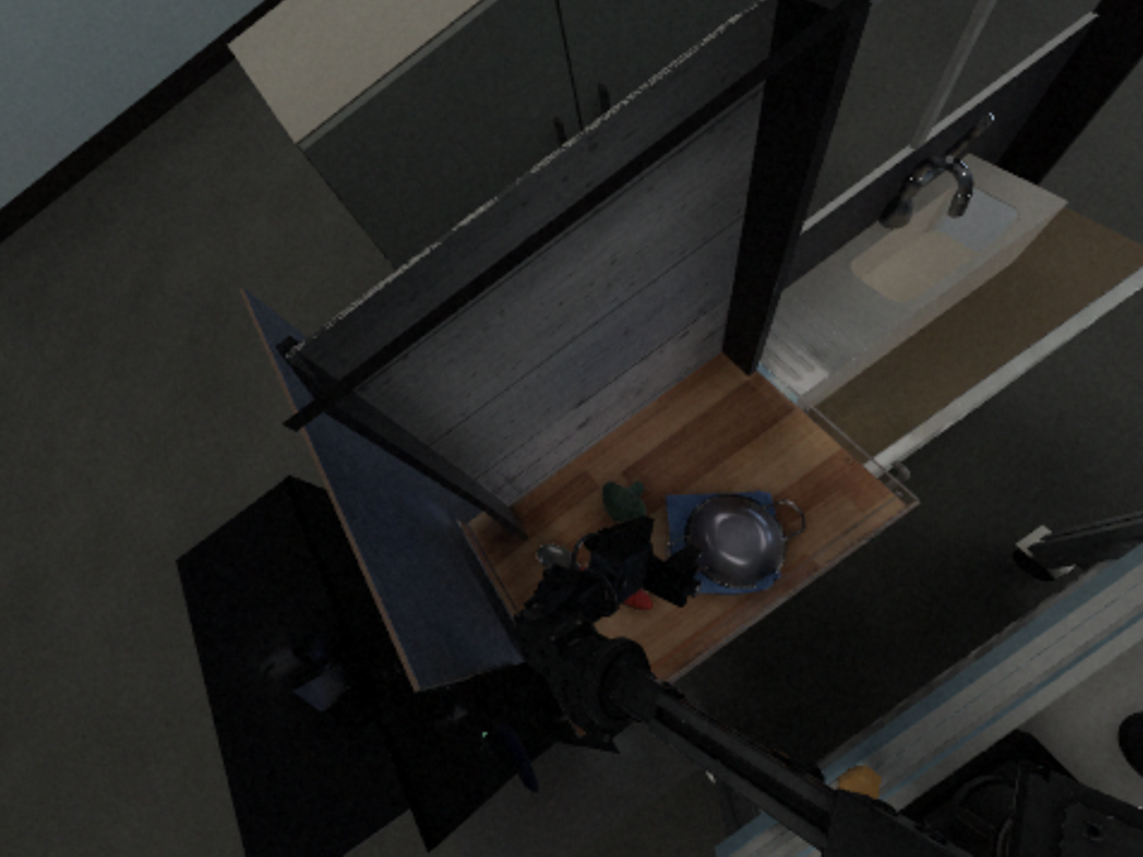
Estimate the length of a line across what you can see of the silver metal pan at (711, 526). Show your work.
Physical span ~ 9.3 cm
Edge pixels: (713, 580), (753, 499)
Apparent span = sqrt((753 - 713)**2 + (580 - 499)**2) = 90 px
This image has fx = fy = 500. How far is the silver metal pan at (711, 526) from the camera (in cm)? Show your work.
Distance from the camera = focal length * physical span / apparent span = 500 * 9.3 / 90 = 51.7 cm
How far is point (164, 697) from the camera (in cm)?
127.1
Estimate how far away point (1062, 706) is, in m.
0.45
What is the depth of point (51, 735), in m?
1.33
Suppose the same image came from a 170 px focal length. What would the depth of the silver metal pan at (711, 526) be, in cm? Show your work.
Distance from the camera = focal length * physical span / apparent span = 170 * 9.3 / 90 = 17.6 cm
